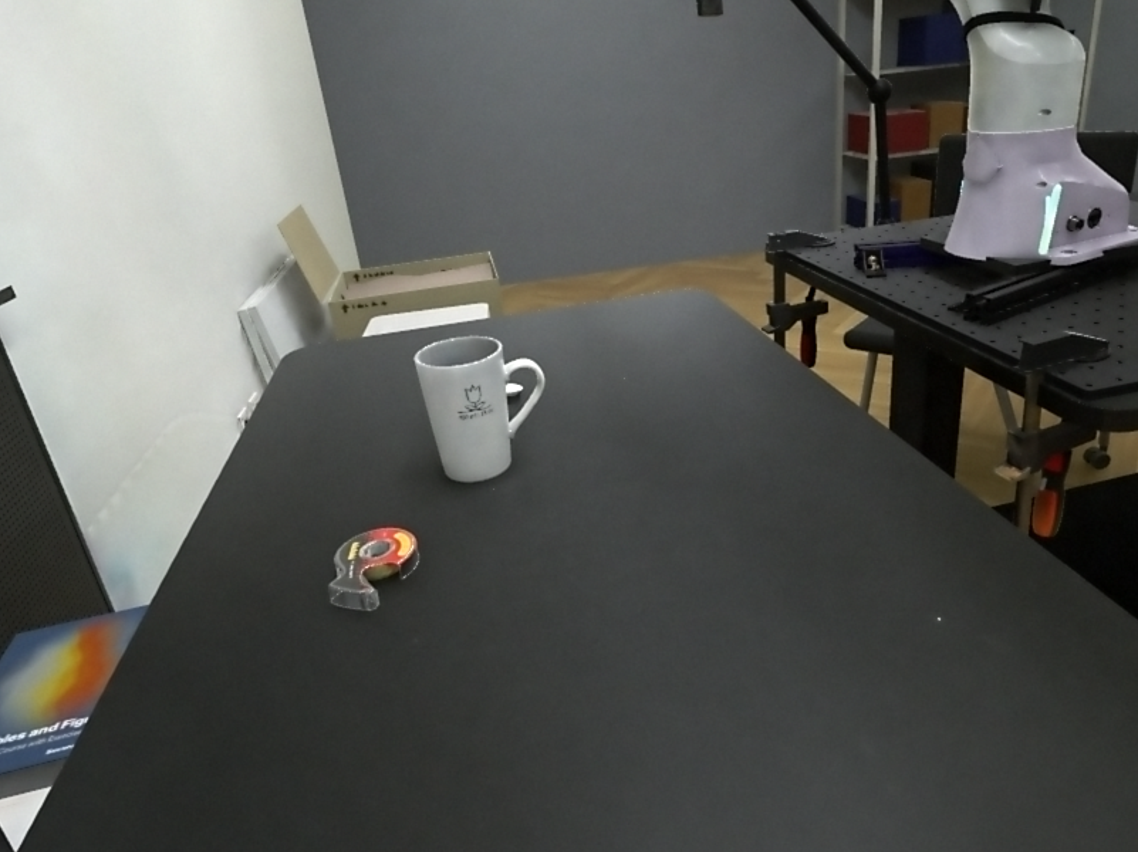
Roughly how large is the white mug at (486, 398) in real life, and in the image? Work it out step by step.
True size ~ 14.1 cm
Edges: (470, 336), (505, 469)
Size in the image = sqrt((505 - 470)**2 + (469 - 336)**2) = 138 px
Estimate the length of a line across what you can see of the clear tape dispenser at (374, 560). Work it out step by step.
True size ~ 8.6 cm
Edges: (334, 603), (404, 530)
Size in the image = sqrt((404 - 334)**2 + (603 - 530)**2) = 101 px
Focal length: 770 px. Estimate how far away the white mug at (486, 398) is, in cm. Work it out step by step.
Distance = focal length * true size / size in the image = 770 * 14.1 / 138 = 78.7 cm
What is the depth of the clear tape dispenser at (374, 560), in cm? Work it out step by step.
Distance = focal length * true size / size in the image = 770 * 8.6 / 101 = 65.6 cm
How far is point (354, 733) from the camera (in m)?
0.485
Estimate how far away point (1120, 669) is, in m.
0.476
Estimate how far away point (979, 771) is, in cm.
42.0
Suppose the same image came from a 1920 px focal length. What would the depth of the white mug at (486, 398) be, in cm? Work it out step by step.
Distance = focal length * true size / size in the image = 1920 * 14.1 / 138 = 196.2 cm
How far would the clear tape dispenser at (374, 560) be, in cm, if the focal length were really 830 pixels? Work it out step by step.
Distance = focal length * true size / size in the image = 830 * 8.6 / 101 = 70.7 cm
